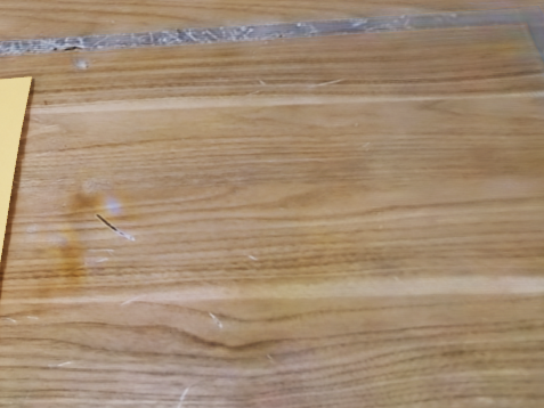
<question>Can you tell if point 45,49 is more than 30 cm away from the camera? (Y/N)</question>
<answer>Y.</answer>
